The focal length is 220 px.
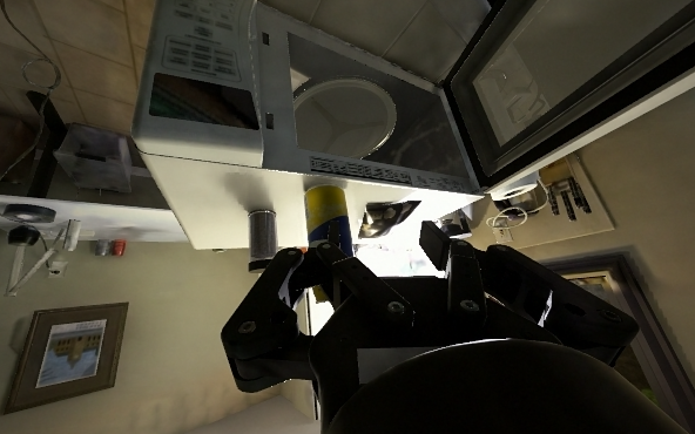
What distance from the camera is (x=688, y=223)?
2.376 feet

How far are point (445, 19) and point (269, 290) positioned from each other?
551 mm

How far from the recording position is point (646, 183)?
799 mm

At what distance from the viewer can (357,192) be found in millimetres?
330

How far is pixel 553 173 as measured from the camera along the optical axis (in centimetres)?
85.9

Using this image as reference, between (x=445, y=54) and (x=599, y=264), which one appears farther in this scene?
(x=599, y=264)

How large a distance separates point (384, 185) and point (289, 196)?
5.44 inches

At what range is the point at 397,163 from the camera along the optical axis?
0.637 meters

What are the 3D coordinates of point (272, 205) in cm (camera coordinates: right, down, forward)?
(-11.5, -1.6, 32.7)

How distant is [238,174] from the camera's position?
239mm

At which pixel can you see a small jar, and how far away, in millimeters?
[260,226], 317 millimeters

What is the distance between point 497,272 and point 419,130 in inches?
20.58

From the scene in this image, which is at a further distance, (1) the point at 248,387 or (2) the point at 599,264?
(2) the point at 599,264

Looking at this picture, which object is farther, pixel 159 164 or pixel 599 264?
pixel 599 264

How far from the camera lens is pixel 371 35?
0.418 m

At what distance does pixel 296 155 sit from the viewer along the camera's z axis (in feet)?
0.876

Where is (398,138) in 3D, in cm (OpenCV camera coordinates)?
(14.2, -22.2, 62.9)

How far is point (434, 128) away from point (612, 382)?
0.566 metres
